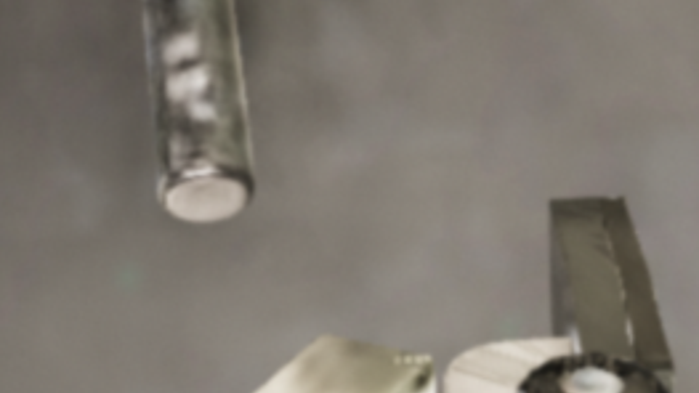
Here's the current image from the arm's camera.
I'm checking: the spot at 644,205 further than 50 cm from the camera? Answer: No
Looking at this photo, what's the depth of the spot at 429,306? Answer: Along the camera's viewing axis, the spot at 429,306 is 22.1 cm out.
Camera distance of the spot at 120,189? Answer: Looking through the camera, the spot at 120,189 is about 23.4 cm away.
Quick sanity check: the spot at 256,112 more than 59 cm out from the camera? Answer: No
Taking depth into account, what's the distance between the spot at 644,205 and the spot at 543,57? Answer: The vector from the spot at 644,205 to the spot at 543,57 has a length of 3.0 cm.
